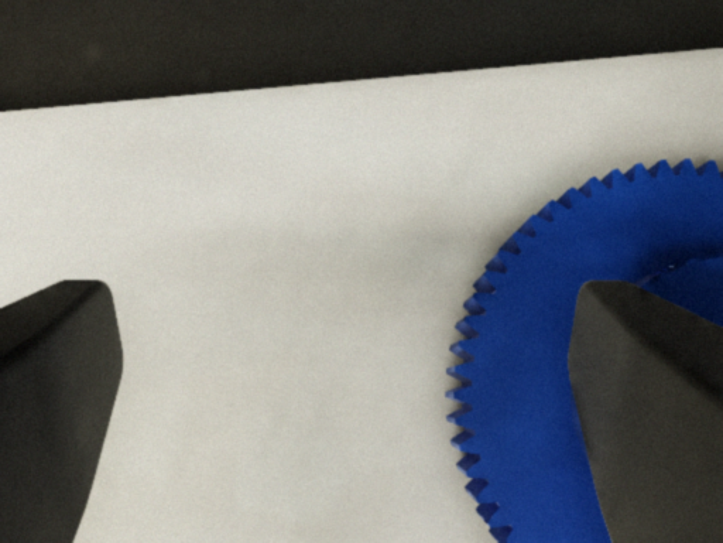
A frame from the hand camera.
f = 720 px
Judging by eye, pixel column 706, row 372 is 5 centimeters from the camera.
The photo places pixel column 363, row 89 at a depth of 11 centimeters.
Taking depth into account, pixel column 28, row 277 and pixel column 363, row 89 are 6 centimeters apart.
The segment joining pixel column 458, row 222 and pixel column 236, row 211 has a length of 3 centimeters.
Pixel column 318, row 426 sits 10 centimeters from the camera.
